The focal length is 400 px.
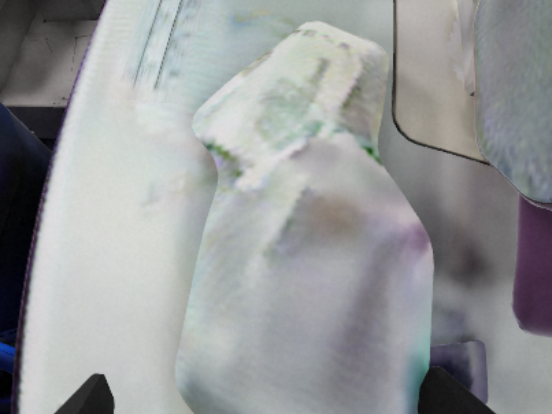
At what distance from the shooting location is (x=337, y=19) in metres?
0.161

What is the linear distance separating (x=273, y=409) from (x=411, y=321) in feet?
0.150

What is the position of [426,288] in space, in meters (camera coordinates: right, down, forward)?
(0.043, 0.022, 0.106)

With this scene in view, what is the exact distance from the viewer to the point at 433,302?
14.1 centimetres

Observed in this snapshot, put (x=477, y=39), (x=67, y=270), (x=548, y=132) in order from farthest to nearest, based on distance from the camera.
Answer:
(x=67, y=270) > (x=477, y=39) > (x=548, y=132)

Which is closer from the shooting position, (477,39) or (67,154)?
(477,39)

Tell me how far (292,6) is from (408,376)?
150 mm

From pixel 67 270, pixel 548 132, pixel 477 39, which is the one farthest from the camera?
pixel 67 270

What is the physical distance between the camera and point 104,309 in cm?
13.1

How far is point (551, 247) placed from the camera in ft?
0.269

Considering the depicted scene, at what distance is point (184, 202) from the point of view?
14.0cm

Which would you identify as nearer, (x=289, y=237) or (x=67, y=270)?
(x=289, y=237)

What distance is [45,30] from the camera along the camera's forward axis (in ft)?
2.113

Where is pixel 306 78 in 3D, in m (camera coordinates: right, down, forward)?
(0.010, -0.042, 0.126)

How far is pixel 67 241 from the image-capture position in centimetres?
13.4

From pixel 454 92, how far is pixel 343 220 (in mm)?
95

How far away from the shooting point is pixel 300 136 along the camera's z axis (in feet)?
0.387

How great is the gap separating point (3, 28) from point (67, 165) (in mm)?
665

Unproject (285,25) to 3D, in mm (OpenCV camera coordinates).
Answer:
(5, -77, 158)

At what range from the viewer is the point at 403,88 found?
15.7 cm

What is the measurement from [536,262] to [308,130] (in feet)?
0.241

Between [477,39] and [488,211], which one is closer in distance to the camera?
[477,39]
